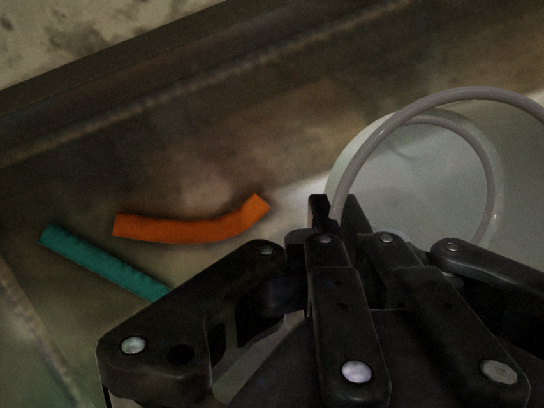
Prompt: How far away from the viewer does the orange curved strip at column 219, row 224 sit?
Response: approx. 10.8 inches

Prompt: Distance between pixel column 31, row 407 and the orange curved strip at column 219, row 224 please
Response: approx. 6.7 inches

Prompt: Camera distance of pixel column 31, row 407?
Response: approx. 10.5 inches

